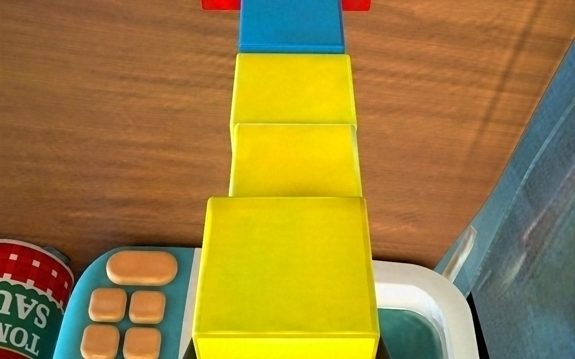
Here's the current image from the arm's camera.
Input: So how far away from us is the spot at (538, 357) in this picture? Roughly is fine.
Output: Estimated at 0.53 metres.
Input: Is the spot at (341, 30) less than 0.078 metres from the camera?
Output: no
